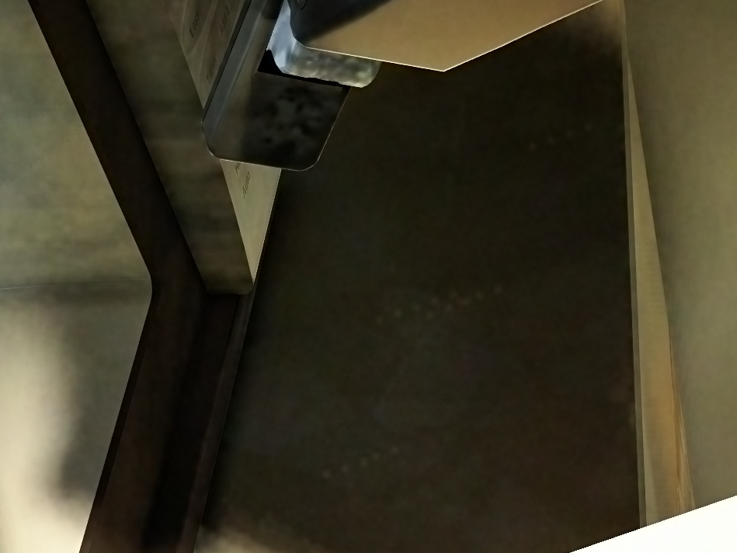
Estimate, in the real 3D scene, the distance from pixel (624, 129) to pixel (690, 485). Answer in centimetres. -> 39.5
Guess how far pixel (624, 129) is from the lens. Answer in centimetres. -> 77.1
Could you estimate how far pixel (88, 502) is from the camera? Answer in centimetres. -> 60.9
distance from camera to pixel (324, 257)? Answer in centimetres. -> 75.4
Give the depth of pixel (54, 111) relative to the camera. Answer in centimetres. -> 61.3
Camera distance of pixel (24, 1)? Answer in centimetres. -> 57.9
How far is pixel (690, 485) from where the picture was taken? Answer in centimetres. -> 110.3
